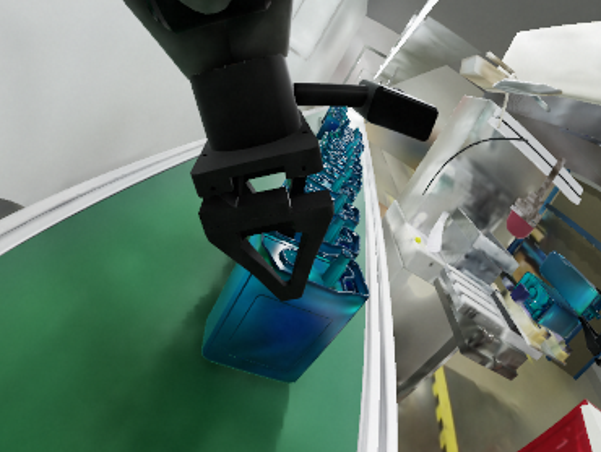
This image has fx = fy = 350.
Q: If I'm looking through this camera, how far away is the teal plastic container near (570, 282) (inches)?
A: I'd estimate 17.8 in.
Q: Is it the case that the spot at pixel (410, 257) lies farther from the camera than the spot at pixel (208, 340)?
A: Yes.
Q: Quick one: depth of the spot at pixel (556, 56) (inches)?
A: I'd say 20.7 in.
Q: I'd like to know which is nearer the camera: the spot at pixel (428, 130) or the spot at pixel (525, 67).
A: The spot at pixel (428, 130) sits closer.
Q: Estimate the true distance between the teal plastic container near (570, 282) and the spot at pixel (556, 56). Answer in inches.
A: roughly 17.4 in
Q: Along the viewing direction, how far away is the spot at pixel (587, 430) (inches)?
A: That's 24.2 in.
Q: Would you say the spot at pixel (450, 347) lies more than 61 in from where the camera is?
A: No.
